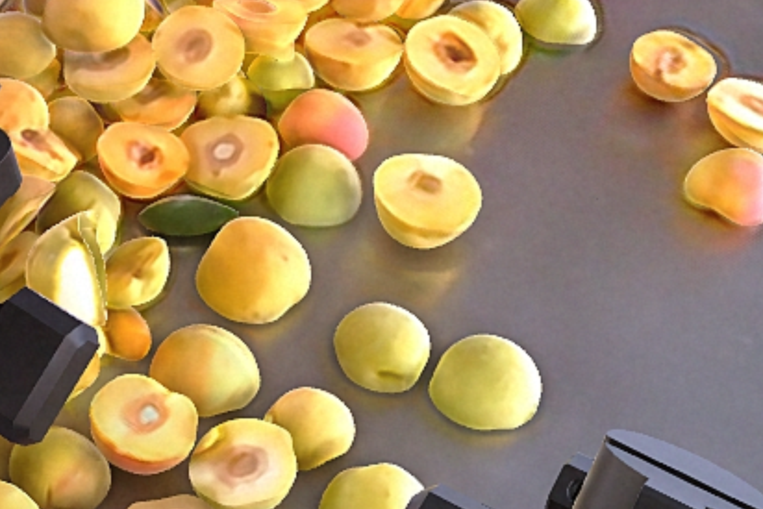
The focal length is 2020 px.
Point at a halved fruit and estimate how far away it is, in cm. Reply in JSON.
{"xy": [162, 424], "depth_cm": 117.9}
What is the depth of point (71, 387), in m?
0.904
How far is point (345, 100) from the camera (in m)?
1.386
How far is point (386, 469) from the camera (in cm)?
117.0
